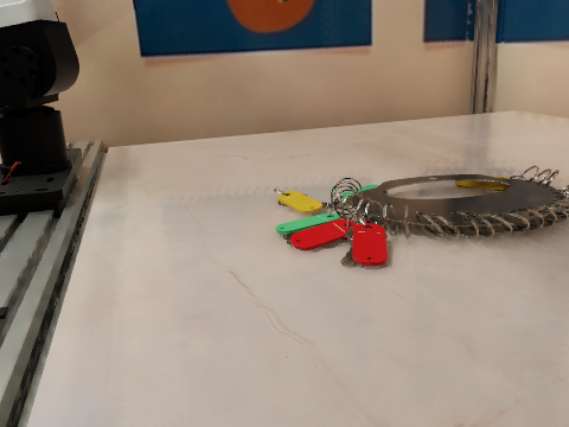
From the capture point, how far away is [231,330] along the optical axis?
24.7cm

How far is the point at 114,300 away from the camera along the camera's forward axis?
11.20 inches

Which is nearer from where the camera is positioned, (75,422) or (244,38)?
(75,422)

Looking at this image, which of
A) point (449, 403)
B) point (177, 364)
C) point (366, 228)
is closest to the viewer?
point (449, 403)

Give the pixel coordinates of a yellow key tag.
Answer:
[309,203]

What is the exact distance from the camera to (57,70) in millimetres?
488

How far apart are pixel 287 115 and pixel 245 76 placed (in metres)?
0.10

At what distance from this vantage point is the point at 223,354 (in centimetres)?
22.8

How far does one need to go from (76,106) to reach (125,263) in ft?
1.93

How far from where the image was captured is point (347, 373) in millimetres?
209

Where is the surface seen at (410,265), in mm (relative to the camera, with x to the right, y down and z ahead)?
(78, 32, 306)

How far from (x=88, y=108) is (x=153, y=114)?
103 mm

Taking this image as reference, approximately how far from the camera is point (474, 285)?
10.88 inches

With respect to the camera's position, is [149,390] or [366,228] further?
[366,228]

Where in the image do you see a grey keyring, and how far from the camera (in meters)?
(486, 206), 0.370 meters

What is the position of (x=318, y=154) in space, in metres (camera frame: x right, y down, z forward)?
(0.043, -0.075, 0.635)

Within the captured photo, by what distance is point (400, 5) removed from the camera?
0.93 m

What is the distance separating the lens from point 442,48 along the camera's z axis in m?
0.97

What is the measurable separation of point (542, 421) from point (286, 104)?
0.80 meters

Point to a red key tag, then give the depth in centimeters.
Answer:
(363, 253), 31.2 centimeters
